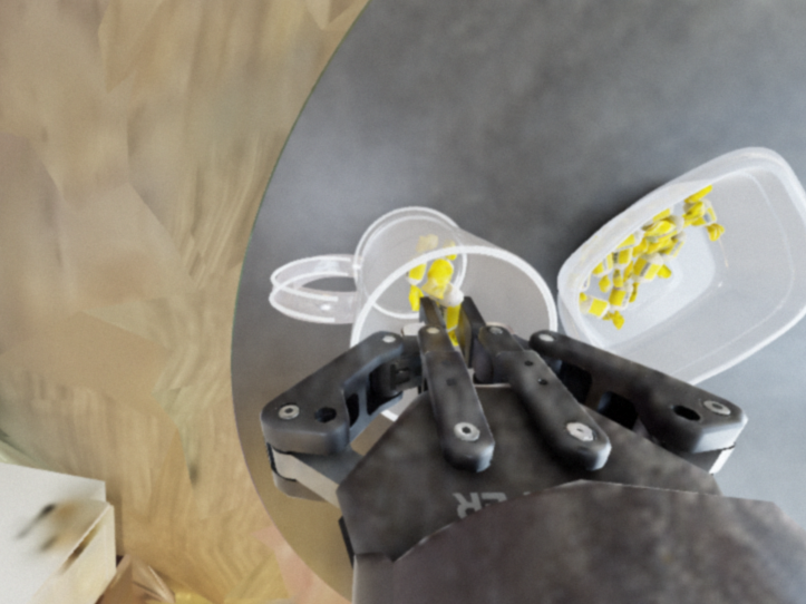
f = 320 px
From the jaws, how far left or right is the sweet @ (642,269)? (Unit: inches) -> Right 7.4 in
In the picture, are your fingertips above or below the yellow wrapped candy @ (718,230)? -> Below
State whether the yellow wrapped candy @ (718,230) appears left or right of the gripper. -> Right
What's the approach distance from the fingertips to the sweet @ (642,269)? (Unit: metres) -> ~0.108 m
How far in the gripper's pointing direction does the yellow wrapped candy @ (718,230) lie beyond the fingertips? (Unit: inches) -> ~4.4 in
